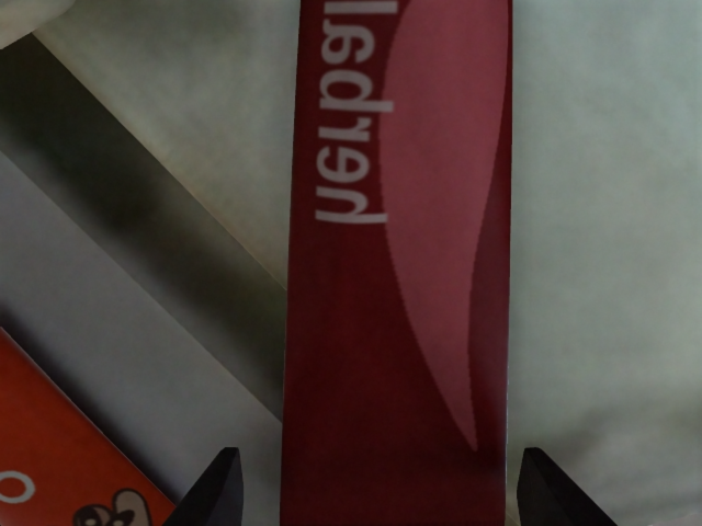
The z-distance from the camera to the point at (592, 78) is 0.124 metres.
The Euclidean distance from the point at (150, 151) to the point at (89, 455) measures 0.072 metres.
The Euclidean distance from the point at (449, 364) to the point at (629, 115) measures 0.057 metres.
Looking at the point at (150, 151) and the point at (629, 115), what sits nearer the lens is the point at (629, 115).
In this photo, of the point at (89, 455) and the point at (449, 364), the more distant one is the point at (89, 455).
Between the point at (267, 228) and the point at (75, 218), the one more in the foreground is the point at (75, 218).
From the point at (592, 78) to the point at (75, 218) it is 0.104 metres.
